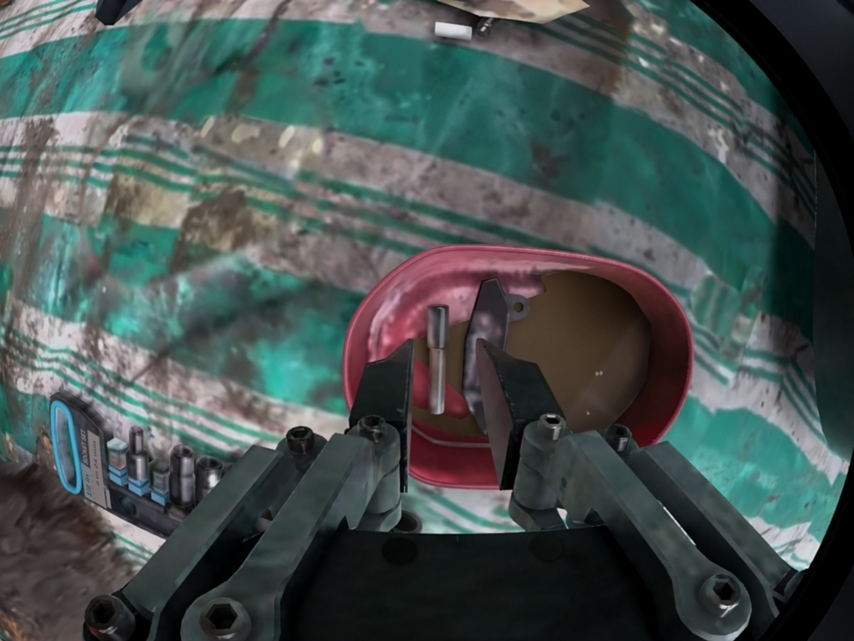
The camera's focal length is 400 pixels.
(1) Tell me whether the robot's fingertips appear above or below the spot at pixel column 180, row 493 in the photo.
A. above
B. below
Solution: A
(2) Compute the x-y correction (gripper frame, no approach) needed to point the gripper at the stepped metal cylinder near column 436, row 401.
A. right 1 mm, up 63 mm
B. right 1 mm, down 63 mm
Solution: B
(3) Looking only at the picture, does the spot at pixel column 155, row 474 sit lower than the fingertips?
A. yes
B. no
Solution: A
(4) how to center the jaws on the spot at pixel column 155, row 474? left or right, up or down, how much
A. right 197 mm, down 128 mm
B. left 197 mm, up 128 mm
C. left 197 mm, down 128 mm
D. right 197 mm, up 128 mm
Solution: C
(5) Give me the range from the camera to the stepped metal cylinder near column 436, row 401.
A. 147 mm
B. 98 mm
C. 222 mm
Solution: C
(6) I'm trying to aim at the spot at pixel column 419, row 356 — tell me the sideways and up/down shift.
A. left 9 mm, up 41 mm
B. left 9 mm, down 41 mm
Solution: B
